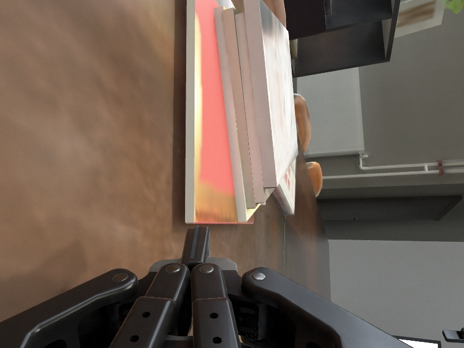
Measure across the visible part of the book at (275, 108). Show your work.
True span ≈ 21.2 cm
Endpoints: (264, 2), (283, 177)
Span in the image = √((283 − 264)² + (177 − 2)²) = 176 px
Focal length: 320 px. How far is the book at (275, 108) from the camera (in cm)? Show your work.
Depth = focal length × true span / span in the image = 320 × 21.2 / 176 = 38.5 cm
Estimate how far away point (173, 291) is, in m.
0.11
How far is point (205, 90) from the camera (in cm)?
33.9
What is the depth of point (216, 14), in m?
0.37
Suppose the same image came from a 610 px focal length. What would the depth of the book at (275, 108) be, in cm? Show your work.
Depth = focal length × true span / span in the image = 610 × 21.2 / 176 = 73.5 cm
